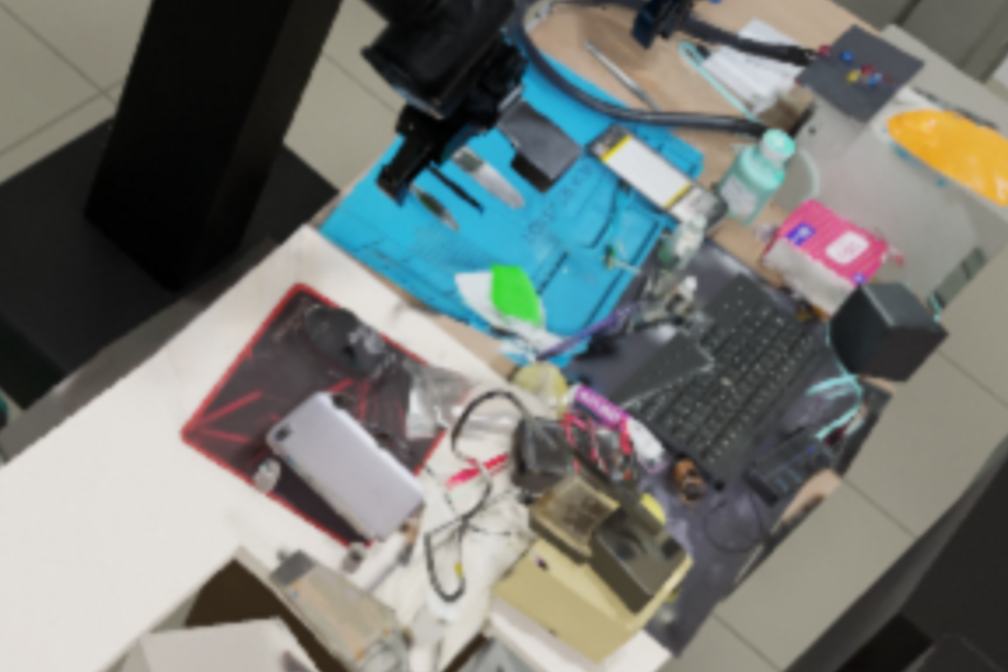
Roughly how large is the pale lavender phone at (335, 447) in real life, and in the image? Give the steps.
Real size ≈ 14.5 cm
Edge pixels: (297, 409), (405, 517)
Apparent size = √((405 − 297)² + (517 − 409)²) = 153 px
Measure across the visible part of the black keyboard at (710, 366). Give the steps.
Real size ≈ 14.1 cm
Edge pixels: (675, 336), (777, 423)
Apparent size = √((777 − 675)² + (423 − 336)²) = 134 px
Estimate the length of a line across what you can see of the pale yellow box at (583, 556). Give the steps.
Real size ≈ 14.6 cm
Edge pixels: (529, 515), (654, 612)
Apparent size = √((654 − 529)² + (612 − 515)²) = 158 px
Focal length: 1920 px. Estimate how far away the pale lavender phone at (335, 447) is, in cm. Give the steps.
Distance = focal length × real size / apparent size = 1920 × 14.5 / 153 = 182.0 cm
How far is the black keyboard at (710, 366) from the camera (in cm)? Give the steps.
Distance = focal length × real size / apparent size = 1920 × 14.1 / 134 = 202.0 cm
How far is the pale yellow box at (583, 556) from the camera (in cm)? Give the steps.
Distance = focal length × real size / apparent size = 1920 × 14.6 / 158 = 177.4 cm
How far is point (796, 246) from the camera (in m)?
2.153
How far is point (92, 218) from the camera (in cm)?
263.0
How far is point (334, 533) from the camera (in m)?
1.785
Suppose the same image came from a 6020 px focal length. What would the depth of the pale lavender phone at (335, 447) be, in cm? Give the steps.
Distance = focal length × real size / apparent size = 6020 × 14.5 / 153 = 570.5 cm
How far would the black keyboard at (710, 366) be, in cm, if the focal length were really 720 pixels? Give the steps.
Distance = focal length × real size / apparent size = 720 × 14.1 / 134 = 75.8 cm
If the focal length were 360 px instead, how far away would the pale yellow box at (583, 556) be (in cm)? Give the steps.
Distance = focal length × real size / apparent size = 360 × 14.6 / 158 = 33.3 cm
